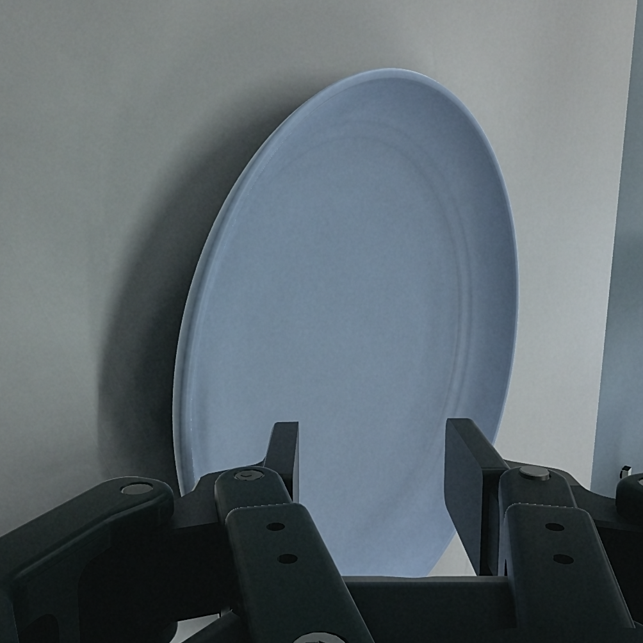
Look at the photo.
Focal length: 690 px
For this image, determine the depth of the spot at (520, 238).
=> Estimated at 0.38 m.
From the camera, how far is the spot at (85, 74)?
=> It's 0.17 m away.
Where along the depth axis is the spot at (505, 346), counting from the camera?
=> Roughly 0.32 m.
